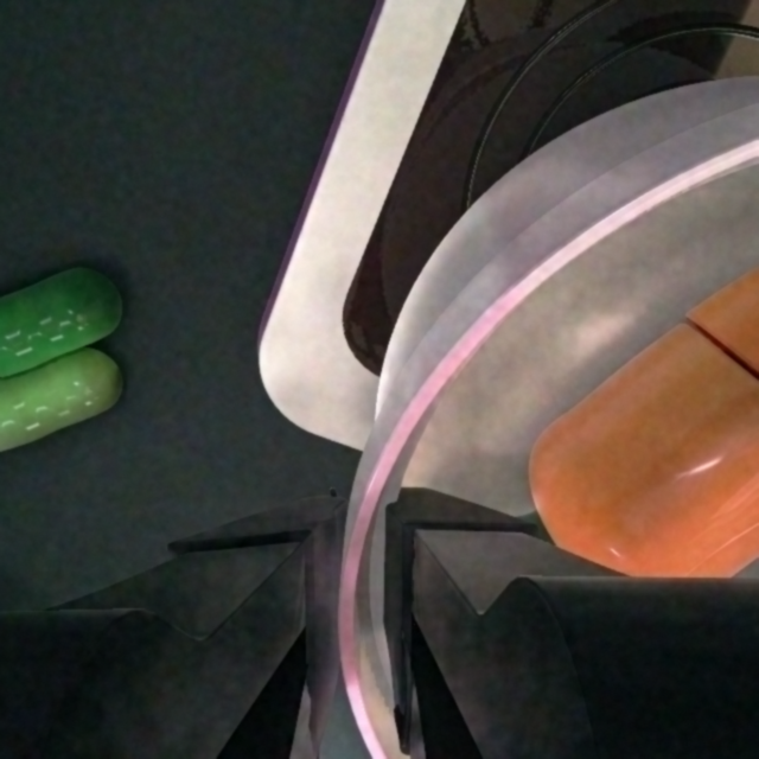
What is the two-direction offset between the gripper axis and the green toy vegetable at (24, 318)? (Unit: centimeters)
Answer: It's 8.4 centimeters left and 1.7 centimeters up in the gripper's frame.
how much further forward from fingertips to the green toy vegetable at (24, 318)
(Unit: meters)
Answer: About 0.098 meters along the axis.
